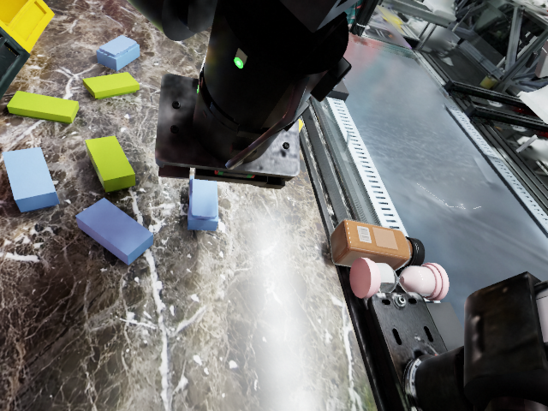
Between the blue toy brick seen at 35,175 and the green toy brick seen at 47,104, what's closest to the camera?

The blue toy brick

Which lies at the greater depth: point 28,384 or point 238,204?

Point 238,204

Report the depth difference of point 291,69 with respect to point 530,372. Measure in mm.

-43 millimetres

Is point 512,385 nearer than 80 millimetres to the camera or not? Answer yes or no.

No

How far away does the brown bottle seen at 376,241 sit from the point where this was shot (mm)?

352 millimetres

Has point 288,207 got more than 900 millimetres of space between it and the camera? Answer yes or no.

No

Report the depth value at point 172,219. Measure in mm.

340 millimetres

